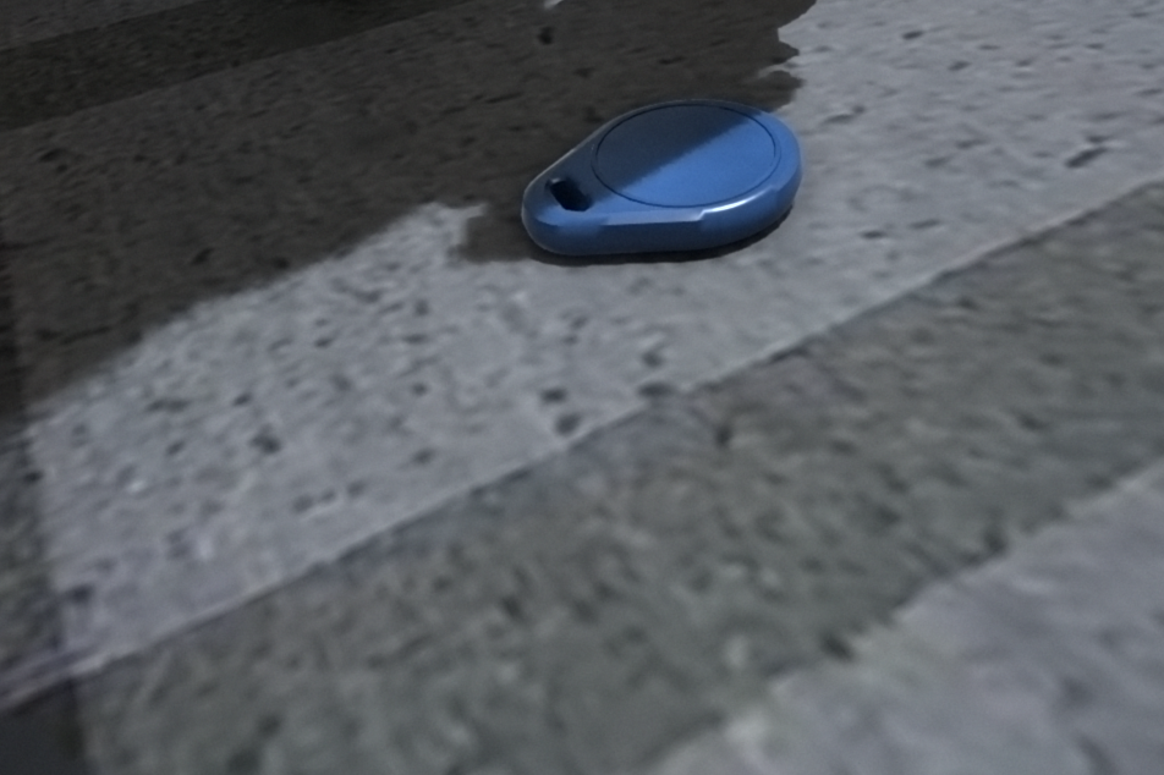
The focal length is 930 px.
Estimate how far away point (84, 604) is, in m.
0.07
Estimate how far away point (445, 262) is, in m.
0.10
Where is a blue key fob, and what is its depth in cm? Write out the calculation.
Position in the image: (755, 171)
Opposite edges: (530, 182), (803, 169)
Size in the image = √((803 - 530)² + (182 - 169)²) = 273 px
True size ≈ 3.1 cm
Depth = focal length × true size / size in the image = 930 × 3.1 / 273 = 10.6 cm
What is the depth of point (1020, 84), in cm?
12.4
